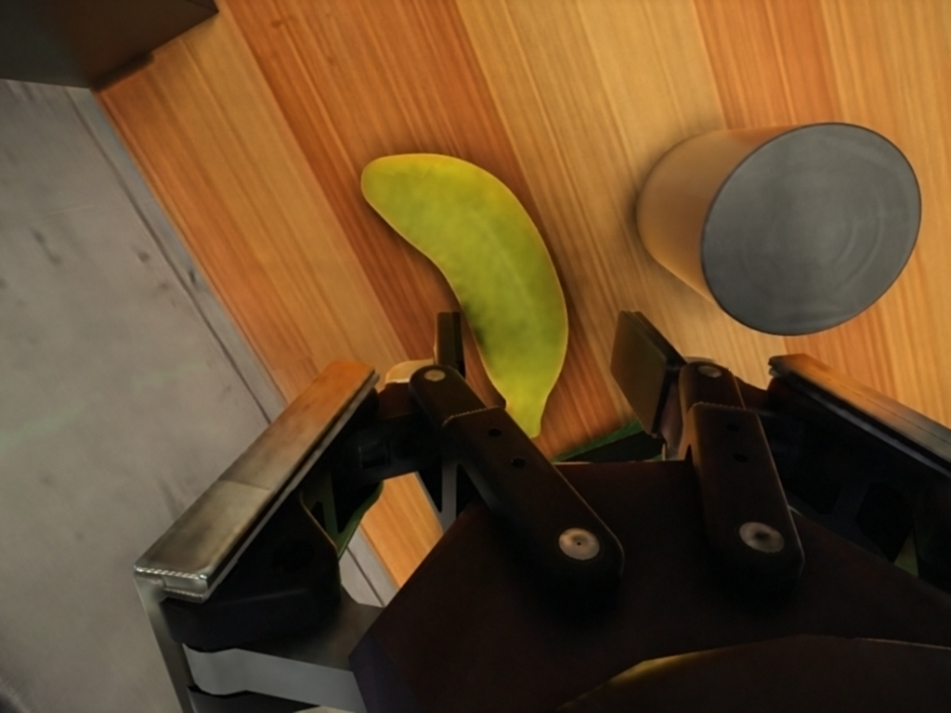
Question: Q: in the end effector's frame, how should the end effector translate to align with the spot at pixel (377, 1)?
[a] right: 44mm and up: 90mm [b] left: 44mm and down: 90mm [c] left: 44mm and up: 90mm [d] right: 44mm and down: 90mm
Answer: [c]

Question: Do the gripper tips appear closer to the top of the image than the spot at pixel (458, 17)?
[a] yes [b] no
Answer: [b]

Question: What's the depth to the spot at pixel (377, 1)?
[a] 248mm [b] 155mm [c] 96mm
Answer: [b]

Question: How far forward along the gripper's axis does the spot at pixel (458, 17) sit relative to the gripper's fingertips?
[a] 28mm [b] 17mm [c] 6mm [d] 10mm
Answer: [a]

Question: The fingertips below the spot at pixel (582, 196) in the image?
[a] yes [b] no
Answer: [a]

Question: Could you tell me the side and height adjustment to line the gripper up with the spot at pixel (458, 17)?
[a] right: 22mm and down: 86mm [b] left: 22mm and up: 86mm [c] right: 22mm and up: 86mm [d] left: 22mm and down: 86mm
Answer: [b]

